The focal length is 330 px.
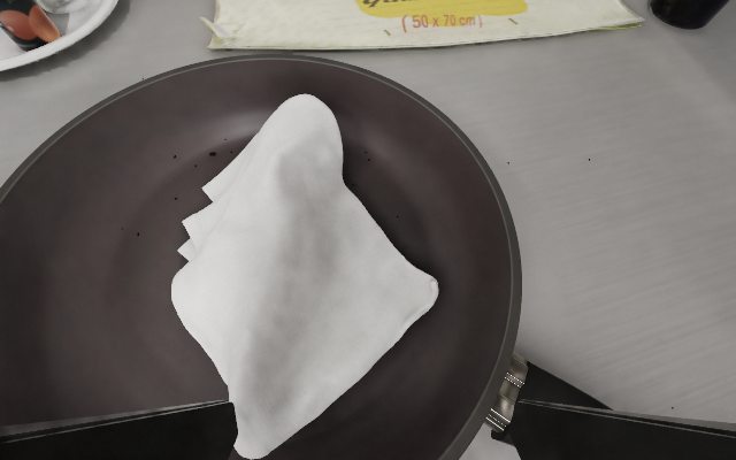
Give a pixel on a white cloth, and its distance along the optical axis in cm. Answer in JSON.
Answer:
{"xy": [267, 252], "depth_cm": 18.1}

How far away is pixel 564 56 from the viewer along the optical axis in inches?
14.85

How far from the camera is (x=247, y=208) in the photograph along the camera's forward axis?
20.0cm

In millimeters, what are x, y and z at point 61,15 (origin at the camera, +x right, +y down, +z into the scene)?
(-336, -235, 360)

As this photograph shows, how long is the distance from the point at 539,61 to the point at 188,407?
44.5 cm

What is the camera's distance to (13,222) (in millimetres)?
197

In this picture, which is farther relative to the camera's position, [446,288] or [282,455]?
[446,288]

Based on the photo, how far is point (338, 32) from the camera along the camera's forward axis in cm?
35.9

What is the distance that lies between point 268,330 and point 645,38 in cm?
53.9

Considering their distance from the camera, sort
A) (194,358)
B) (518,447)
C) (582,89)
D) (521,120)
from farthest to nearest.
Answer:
(582,89) → (521,120) → (194,358) → (518,447)

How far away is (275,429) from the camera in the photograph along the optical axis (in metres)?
0.163

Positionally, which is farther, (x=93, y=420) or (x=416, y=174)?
(x=416, y=174)

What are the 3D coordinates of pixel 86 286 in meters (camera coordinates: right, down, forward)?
(-0.191, 0.039, 0.222)

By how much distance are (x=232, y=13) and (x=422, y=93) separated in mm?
234

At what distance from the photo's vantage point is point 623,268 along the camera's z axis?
0.851ft

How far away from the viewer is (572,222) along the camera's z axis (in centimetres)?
27.6

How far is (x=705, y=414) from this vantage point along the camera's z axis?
21.5 cm

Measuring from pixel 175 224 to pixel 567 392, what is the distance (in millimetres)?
273
